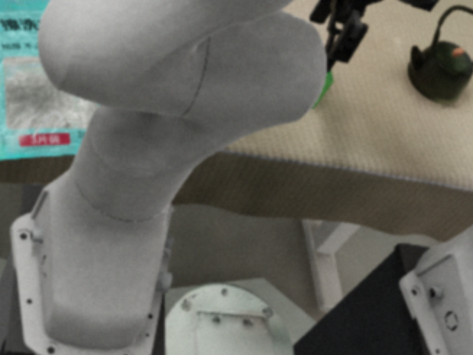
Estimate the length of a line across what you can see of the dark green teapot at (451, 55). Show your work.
Physical size: about 6.4 cm
Endpoints: (439, 43), (468, 73)
Size in the image = sqrt((468 - 439)^2 + (73 - 43)^2) = 42 px
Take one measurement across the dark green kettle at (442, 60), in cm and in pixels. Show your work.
Physical size: about 15.3 cm
Endpoints: (425, 96), (468, 7)
Size in the image = sqrt((468 - 425)^2 + (96 - 7)^2) = 99 px
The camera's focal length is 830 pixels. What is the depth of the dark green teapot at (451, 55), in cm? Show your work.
Depth = focal length * physical size / size in the image = 830 * 6.4 / 42 = 126.5 cm
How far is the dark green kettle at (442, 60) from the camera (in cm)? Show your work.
Depth = focal length * physical size / size in the image = 830 * 15.3 / 99 = 128.3 cm
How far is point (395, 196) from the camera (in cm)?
124.6
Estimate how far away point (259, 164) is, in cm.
115.2
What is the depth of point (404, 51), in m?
1.387
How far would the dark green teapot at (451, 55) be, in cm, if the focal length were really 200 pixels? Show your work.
Depth = focal length * physical size / size in the image = 200 * 6.4 / 42 = 30.5 cm
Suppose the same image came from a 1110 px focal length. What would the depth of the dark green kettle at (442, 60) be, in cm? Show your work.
Depth = focal length * physical size / size in the image = 1110 * 15.3 / 99 = 171.5 cm
